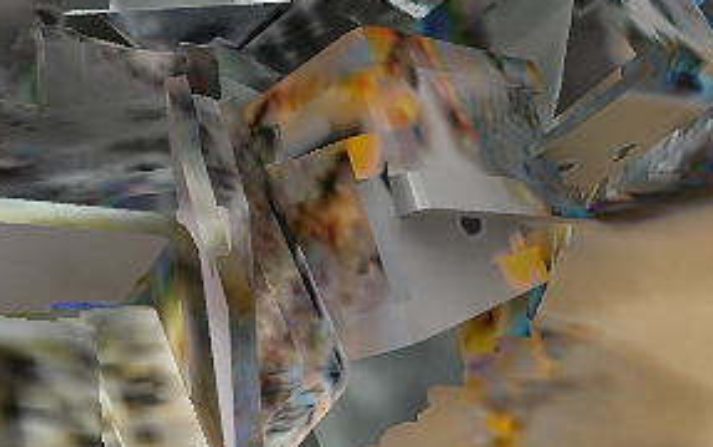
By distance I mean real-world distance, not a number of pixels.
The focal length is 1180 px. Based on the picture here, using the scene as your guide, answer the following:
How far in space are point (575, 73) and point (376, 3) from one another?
0.092 ft

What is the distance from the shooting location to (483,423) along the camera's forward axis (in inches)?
5.59

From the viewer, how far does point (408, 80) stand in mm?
126

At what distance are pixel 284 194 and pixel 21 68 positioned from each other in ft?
0.097

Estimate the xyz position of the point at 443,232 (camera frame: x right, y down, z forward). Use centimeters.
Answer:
(0.9, 0.1, 12.6)

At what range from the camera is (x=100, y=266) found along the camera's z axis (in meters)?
0.072

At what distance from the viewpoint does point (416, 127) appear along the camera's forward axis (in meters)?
0.124

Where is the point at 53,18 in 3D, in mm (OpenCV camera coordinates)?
(-30, -20, 114)

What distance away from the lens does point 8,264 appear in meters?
0.070

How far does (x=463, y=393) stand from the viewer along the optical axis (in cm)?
14.7

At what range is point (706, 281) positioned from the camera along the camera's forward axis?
176 millimetres

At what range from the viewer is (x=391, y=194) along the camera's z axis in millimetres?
121

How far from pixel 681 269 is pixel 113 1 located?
10.5 cm

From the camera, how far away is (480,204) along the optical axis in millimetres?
126

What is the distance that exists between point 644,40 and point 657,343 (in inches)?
1.88

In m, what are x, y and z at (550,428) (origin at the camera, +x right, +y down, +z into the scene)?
(0.023, 0.024, 0.141)
